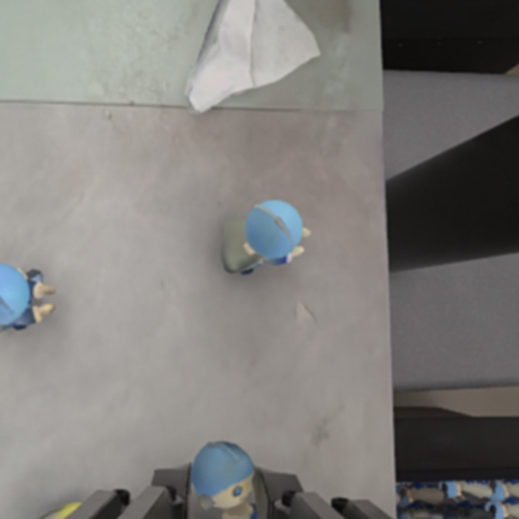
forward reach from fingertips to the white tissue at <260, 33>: 7.0 centimeters
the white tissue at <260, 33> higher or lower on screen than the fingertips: Higher
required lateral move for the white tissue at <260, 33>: Right
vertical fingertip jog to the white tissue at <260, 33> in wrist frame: Up 20.1 centimeters
